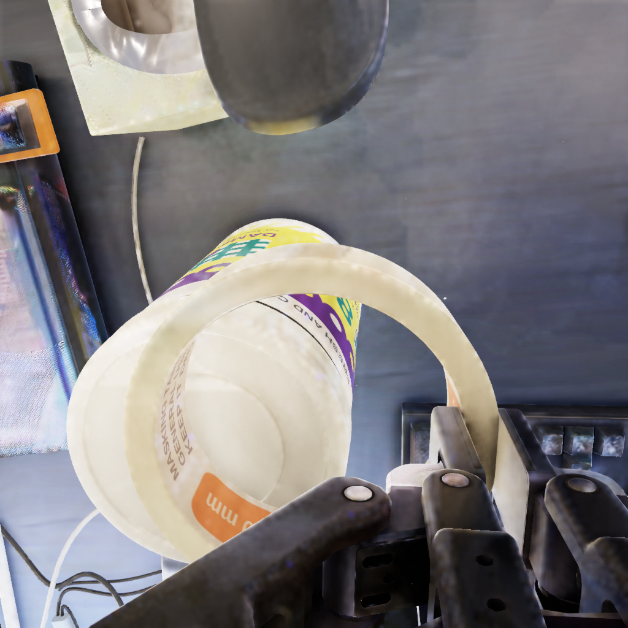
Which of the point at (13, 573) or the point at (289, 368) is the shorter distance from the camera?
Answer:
The point at (289, 368)
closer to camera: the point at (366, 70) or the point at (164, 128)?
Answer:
The point at (366, 70)
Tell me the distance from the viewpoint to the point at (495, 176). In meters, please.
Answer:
Around 0.398 m
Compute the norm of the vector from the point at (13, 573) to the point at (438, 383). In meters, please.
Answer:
Around 0.381 m
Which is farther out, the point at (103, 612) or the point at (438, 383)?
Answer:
The point at (103, 612)
